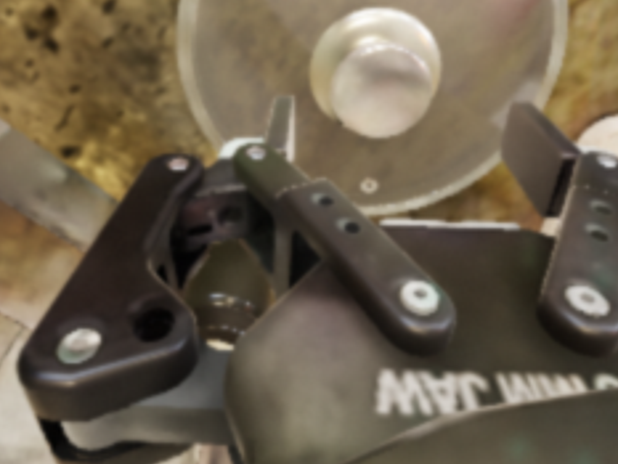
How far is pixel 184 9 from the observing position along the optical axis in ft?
0.665

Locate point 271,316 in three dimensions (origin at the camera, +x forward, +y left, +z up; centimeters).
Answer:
(8.1, 0.6, -1.2)

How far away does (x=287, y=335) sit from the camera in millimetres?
78

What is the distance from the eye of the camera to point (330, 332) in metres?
0.078

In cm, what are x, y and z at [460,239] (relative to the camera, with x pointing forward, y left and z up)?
(9.5, -3.0, 0.0)

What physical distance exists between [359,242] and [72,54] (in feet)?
0.717

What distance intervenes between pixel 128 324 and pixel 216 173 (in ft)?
0.166

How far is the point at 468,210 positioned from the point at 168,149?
0.187 m

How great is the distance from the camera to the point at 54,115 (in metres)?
0.253

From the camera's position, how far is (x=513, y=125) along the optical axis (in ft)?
0.497

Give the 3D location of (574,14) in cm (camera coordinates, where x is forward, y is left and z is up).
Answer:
(21.8, -13.4, 11.2)

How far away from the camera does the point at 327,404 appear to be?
2.74 inches

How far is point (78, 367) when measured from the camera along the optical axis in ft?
0.232

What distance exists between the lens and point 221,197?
0.113m

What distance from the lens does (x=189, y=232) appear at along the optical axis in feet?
0.382
